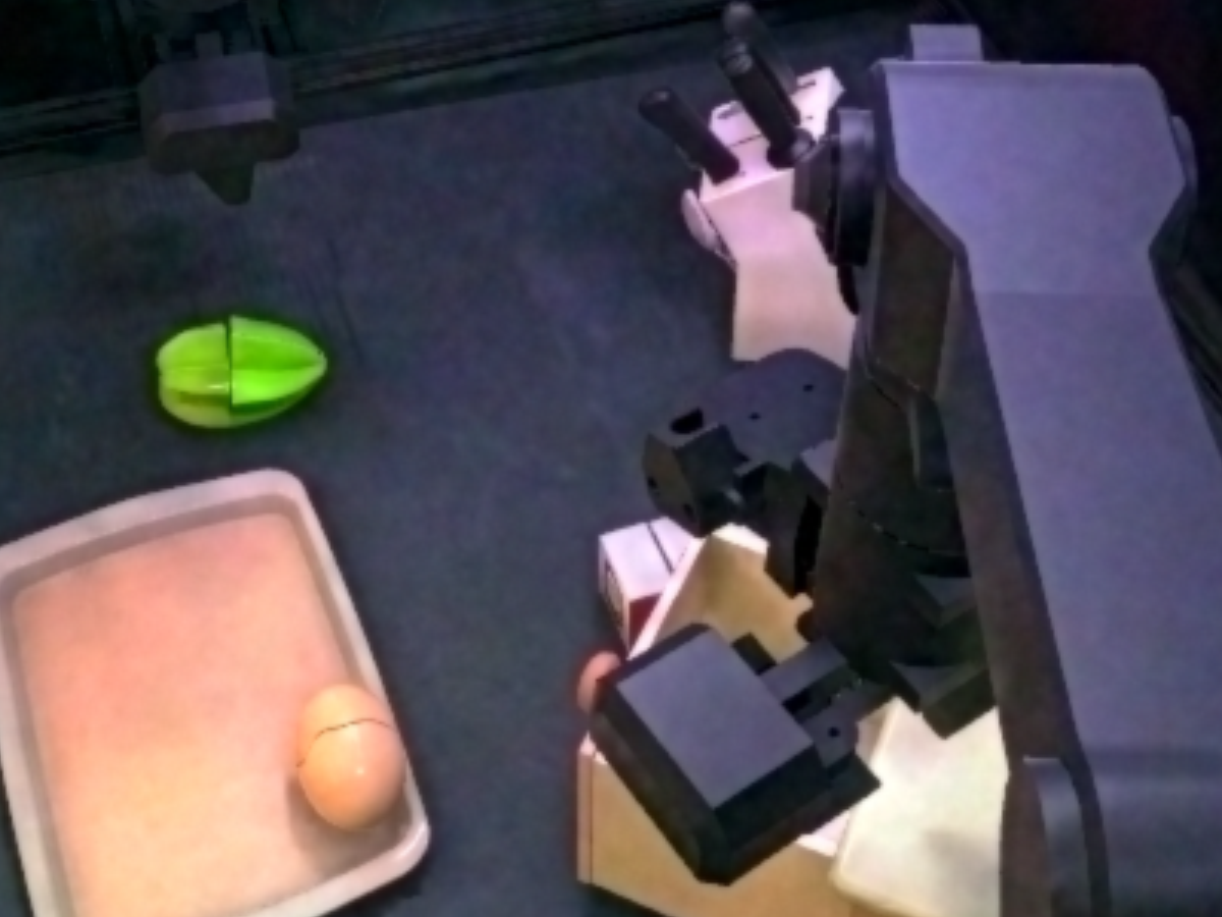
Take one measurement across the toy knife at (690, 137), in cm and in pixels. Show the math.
Real span ≈ 6.0 cm
Edge pixels: (645, 92), (733, 180)
Apparent span = √((733 - 645)² + (180 - 92)²) = 124 px
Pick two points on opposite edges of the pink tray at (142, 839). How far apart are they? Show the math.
Real span ≈ 15.3 cm
Edge pixels: (3, 782), (375, 665)
Apparent span = √((375 - 3)² + (782 - 665)²) = 390 px
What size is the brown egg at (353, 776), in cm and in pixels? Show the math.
Real span ≈ 4.1 cm
Edge pixels: (318, 812), (397, 733)
Apparent span = √((397 - 318)² + (812 - 733)²) = 112 px
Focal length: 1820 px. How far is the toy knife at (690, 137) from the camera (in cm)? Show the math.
Depth = focal length · real span / apparent span = 1820 · 6.0 / 124 = 88.1 cm
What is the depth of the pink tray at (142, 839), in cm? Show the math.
Depth = focal length · real span / apparent span = 1820 · 15.3 / 390 = 71.4 cm
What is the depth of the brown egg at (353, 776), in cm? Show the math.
Depth = focal length · real span / apparent span = 1820 · 4.1 / 112 = 66.6 cm
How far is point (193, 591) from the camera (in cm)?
80.6
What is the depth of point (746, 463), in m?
0.511
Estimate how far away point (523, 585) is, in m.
0.813
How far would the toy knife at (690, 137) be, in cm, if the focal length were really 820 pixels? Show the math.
Depth = focal length · real span / apparent span = 820 · 6.0 / 124 = 39.7 cm
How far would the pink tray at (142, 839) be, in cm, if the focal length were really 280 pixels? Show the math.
Depth = focal length · real span / apparent span = 280 · 15.3 / 390 = 11.0 cm
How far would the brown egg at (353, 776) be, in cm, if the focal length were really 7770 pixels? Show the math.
Depth = focal length · real span / apparent span = 7770 · 4.1 / 112 = 284.4 cm
